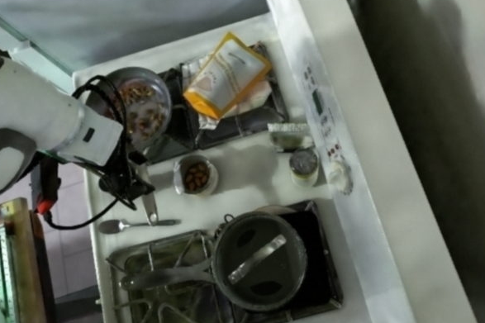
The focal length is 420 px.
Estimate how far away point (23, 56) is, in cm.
101.2
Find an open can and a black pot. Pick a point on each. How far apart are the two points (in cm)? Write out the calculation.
Open can: at (182, 174), depth ≈ 94.1 cm
Black pot: at (136, 284), depth ≈ 74.3 cm
Offset across the image ≈ 17.2 cm
Depth offset = 94.1 − 74.3 = 19.8 cm
Distance = √(offset across the image² + depth offset²) = √(17.2² + 19.8²) = 26.2 cm
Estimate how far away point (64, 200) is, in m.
1.943
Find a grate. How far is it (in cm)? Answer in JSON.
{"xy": [183, 255], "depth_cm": 86.8}
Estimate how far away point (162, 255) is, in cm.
92.9
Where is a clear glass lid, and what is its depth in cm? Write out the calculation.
Position in the image: (267, 267)
Edge pixels: (258, 211), (258, 310)
Size in pixels = 310 − 211 = 99 px
Physical size ≈ 16.6 cm
Distance = focal length × physical size ÷ size in pixels = 420 × 16.6 ÷ 99 = 70.4 cm
